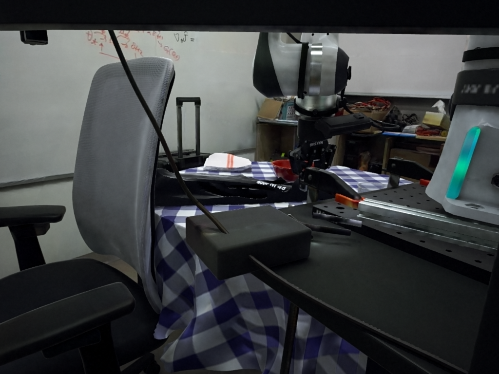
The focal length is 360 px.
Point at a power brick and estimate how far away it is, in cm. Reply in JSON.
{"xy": [225, 254], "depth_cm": 27.8}
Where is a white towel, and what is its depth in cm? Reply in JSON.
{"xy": [222, 159], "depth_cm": 140.2}
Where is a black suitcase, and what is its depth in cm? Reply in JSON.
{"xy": [185, 158], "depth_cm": 207.7}
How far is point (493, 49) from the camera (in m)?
0.34
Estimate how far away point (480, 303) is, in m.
0.27
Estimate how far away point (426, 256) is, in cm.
33.8
